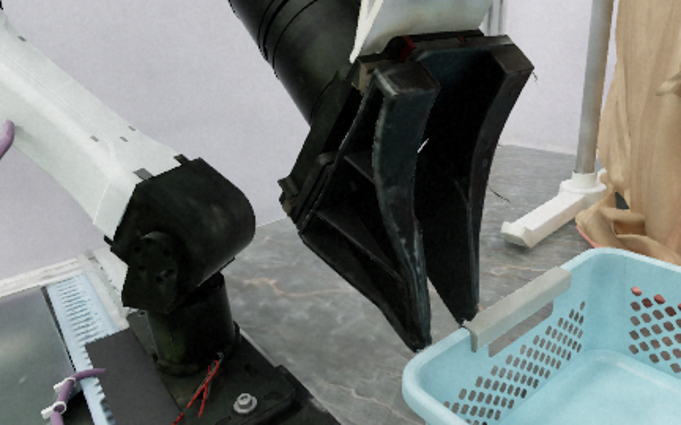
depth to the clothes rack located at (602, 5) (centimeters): 54.4
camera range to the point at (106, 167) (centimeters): 29.8
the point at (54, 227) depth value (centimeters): 57.9
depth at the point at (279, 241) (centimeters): 60.1
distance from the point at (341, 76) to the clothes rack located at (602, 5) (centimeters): 51.6
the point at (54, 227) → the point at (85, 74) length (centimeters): 19.0
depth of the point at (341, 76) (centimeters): 17.2
